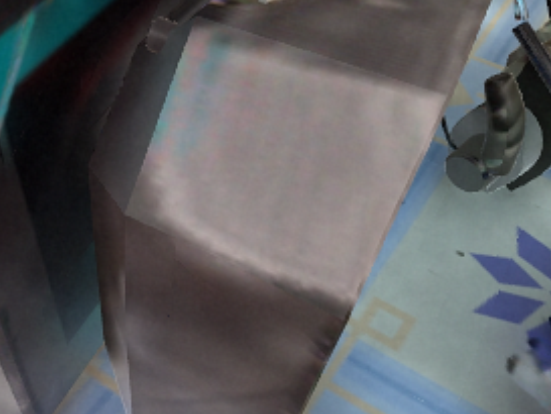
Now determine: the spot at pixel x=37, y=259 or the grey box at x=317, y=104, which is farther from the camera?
the spot at pixel x=37, y=259
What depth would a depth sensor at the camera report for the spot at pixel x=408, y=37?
4.1 inches
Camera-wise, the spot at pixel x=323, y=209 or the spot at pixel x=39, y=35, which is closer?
the spot at pixel x=323, y=209
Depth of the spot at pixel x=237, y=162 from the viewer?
4.0 inches
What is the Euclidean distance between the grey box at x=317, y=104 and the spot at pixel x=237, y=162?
0.6 inches
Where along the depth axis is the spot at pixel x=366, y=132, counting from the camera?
3.8 inches
